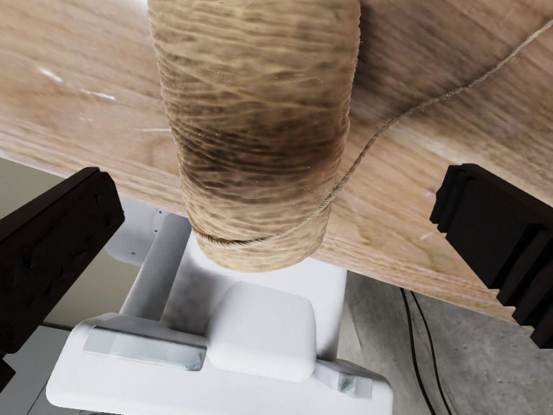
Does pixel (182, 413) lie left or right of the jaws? left
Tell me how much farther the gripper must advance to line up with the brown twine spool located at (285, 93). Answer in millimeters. 18 millimeters
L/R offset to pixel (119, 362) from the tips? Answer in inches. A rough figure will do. left by 8 inches
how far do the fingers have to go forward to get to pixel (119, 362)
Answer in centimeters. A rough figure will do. 13 centimeters
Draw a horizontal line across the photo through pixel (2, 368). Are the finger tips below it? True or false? false
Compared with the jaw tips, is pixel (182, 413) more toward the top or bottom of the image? bottom
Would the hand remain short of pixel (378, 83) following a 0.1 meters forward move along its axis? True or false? false
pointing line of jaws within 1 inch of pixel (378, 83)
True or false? false
